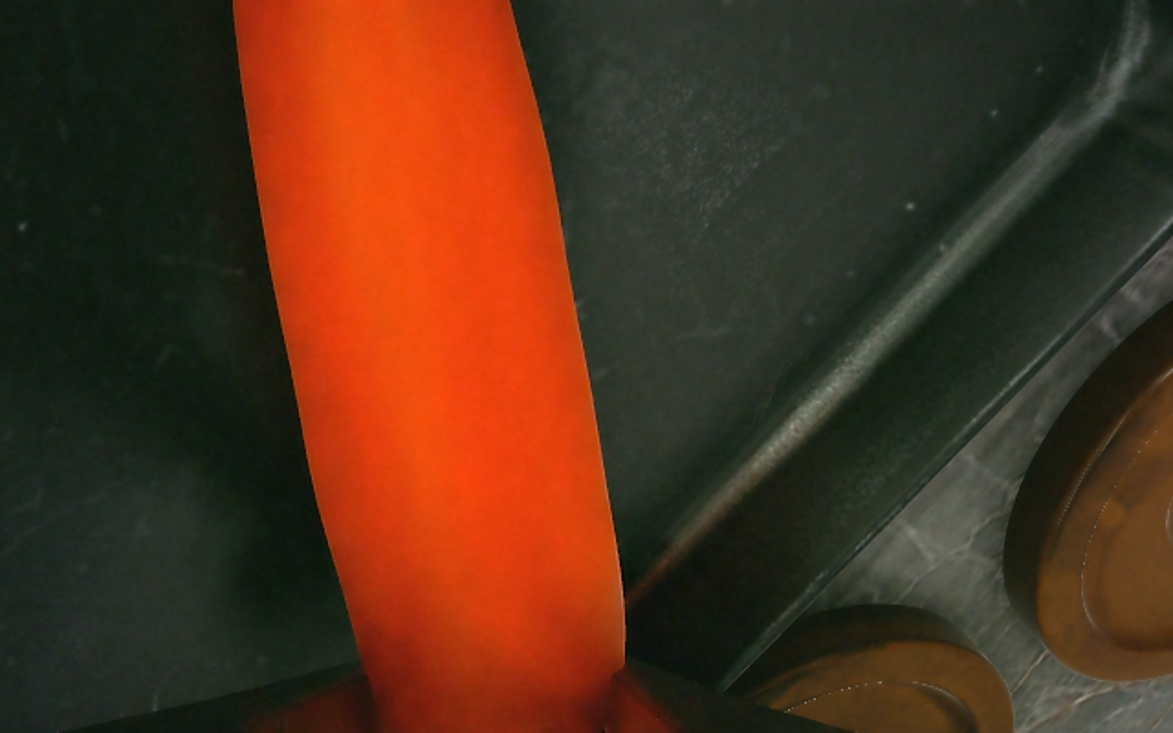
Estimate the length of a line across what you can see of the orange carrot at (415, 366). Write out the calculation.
Physical size ≈ 3.4 cm
Edges: (295, 388), (580, 337)
Size in pixels = √((580 − 295)² + (388 − 337)²) = 290 px
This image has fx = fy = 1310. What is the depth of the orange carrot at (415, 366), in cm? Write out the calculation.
Distance from the camera = focal length × physical size ÷ size in pixels = 1310 × 3.4 ÷ 290 = 15.4 cm
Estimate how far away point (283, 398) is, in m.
0.19
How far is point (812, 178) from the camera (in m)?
0.20
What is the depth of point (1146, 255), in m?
0.21
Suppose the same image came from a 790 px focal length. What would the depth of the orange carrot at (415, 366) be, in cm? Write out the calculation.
Distance from the camera = focal length × physical size ÷ size in pixels = 790 × 3.4 ÷ 290 = 9.3 cm
